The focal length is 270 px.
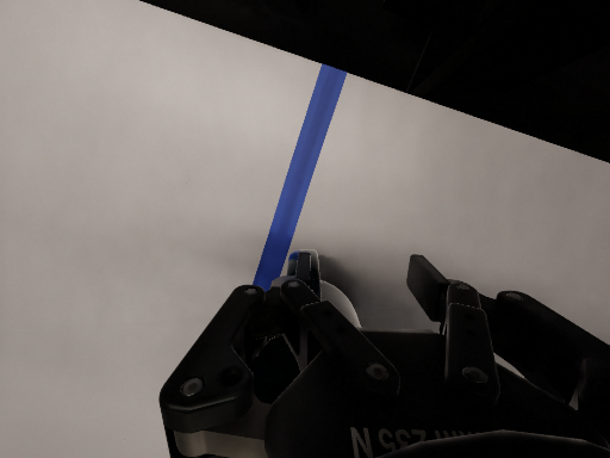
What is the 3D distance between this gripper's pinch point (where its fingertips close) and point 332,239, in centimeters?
9.2

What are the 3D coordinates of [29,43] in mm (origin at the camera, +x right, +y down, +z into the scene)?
(-248, -167, 240)

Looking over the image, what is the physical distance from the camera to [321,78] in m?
0.239

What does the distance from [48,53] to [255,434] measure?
13.79 inches

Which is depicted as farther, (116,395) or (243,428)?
(116,395)

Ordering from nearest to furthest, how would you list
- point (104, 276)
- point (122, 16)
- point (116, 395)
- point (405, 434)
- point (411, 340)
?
point (405, 434), point (411, 340), point (122, 16), point (104, 276), point (116, 395)

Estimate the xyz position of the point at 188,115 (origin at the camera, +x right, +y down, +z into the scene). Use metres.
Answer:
(-0.108, -0.105, 0.247)

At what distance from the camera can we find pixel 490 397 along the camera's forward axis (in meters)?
0.066

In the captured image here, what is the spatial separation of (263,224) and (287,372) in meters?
0.142

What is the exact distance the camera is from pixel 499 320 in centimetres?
11.2

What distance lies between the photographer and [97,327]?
282 millimetres

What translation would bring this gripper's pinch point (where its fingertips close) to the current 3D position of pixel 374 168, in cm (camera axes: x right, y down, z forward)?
(3.2, -8.0, 7.9)

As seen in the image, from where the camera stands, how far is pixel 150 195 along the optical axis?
0.850ft

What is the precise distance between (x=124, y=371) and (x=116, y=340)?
3.7 centimetres

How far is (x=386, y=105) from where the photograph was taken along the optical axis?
24.2 centimetres

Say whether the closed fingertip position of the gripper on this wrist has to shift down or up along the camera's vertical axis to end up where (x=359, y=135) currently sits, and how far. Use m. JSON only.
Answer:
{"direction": "up", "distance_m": 0.109}

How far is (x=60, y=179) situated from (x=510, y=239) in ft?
1.449

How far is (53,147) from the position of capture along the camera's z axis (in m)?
0.254

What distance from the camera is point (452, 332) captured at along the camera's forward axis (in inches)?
3.41

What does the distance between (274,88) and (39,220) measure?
0.265m

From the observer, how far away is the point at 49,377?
0.293m

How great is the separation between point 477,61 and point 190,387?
1.931 ft

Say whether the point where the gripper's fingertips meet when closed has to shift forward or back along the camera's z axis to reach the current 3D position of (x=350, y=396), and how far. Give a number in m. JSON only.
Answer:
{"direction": "back", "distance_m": 0.101}

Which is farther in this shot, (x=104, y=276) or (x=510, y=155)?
(x=104, y=276)

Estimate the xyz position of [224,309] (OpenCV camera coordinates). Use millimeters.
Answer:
(-31, 31, 102)

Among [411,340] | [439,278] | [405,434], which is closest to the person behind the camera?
[405,434]
